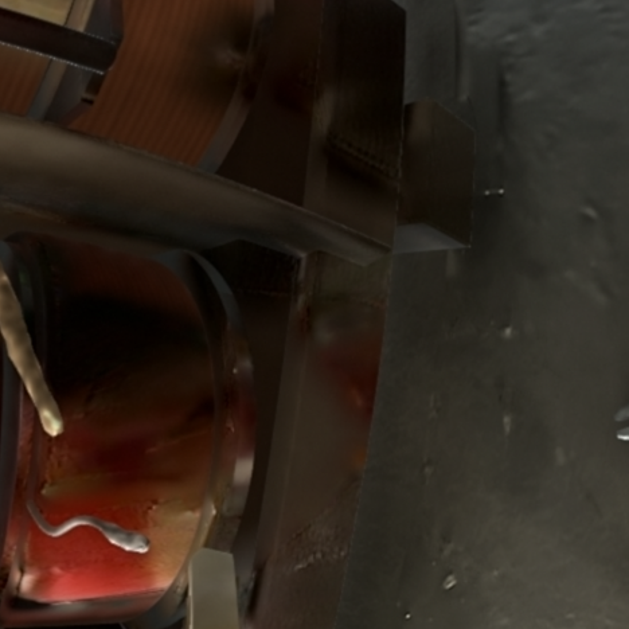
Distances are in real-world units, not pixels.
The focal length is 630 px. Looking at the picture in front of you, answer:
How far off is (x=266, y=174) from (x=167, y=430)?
0.159 m

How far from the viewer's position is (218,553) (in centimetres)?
7.9

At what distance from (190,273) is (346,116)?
13.7cm

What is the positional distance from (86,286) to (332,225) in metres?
0.132

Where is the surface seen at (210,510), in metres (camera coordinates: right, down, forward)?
(-0.049, 0.094, 0.291)

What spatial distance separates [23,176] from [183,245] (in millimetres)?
113

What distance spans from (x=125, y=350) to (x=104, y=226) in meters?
0.088

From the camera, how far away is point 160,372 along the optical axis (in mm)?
277

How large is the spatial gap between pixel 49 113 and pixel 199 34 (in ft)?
0.297

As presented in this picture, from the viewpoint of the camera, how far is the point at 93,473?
24.4 centimetres

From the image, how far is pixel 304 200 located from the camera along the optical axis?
37.2 centimetres

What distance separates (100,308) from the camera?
0.272 m

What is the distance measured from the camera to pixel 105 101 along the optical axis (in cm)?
29.9

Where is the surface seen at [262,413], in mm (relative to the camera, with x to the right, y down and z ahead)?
(-28, 54, 343)

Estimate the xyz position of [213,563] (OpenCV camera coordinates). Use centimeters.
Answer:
(-1.3, 3.2, 7.6)

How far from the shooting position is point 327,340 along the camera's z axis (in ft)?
1.176

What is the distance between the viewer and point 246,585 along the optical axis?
13.06 inches

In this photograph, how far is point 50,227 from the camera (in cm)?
33.0
